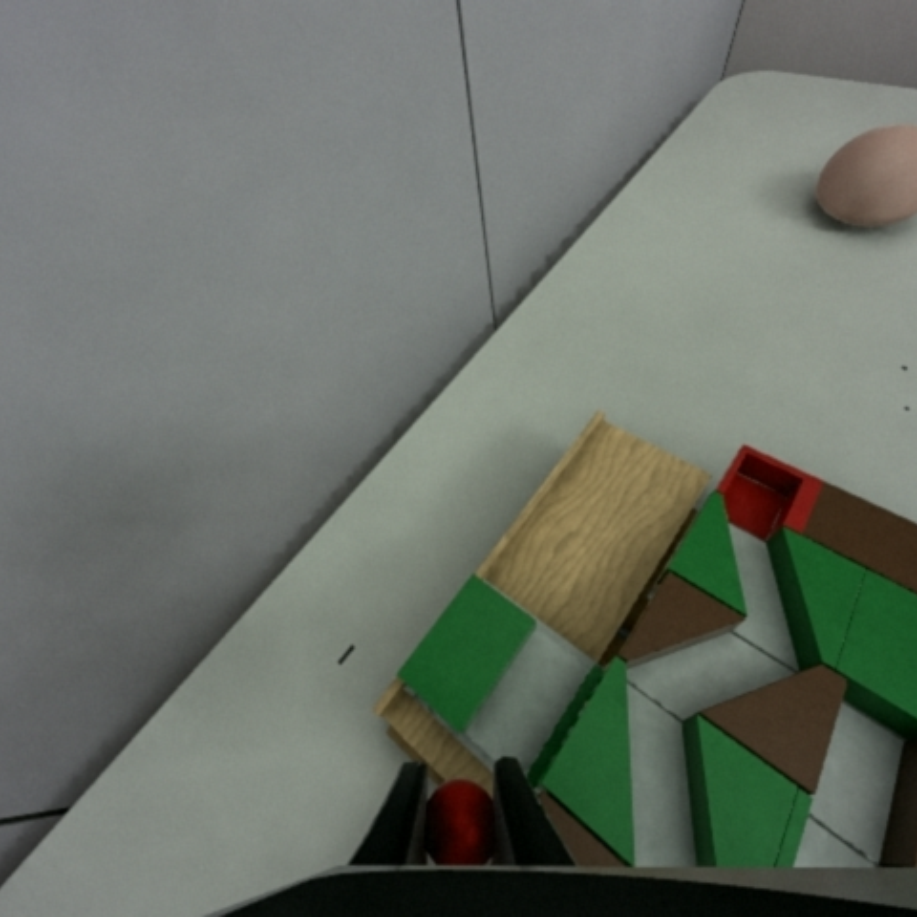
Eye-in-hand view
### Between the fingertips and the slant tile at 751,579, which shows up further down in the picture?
The fingertips

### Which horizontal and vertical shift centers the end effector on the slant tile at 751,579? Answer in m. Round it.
0.12m to the right; 0.03m up

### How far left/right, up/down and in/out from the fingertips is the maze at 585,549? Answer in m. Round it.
0.06m to the right; 0.03m up; 0.10m forward

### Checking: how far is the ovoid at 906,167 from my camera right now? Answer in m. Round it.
0.29m

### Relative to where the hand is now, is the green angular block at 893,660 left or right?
Right

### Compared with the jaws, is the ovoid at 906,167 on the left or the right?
Right

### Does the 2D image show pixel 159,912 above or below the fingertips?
Below

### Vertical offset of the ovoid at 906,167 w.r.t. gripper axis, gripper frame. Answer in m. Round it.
0.25m up

